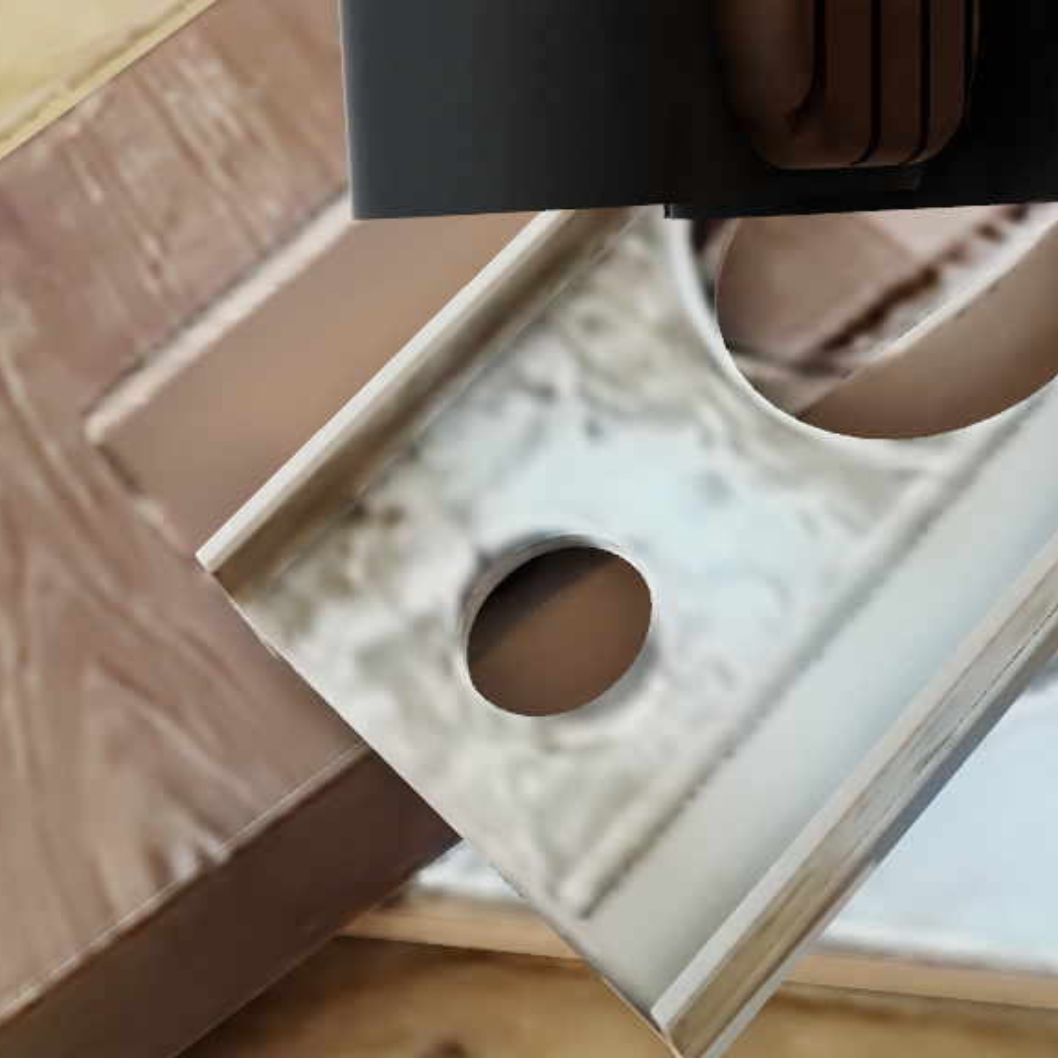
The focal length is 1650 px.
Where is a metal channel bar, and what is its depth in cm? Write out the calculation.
Pixel: (748, 671)
Edges: (517, 235), (1002, 717)
Size in the image = sqrt((1002 - 517)**2 + (717 - 235)**2) = 684 px
Physical size ~ 6.2 cm
Distance from the camera = focal length * physical size / size in the image = 1650 * 6.2 / 684 = 15.0 cm
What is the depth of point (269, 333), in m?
0.200
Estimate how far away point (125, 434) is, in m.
0.200
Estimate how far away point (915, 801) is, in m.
0.146
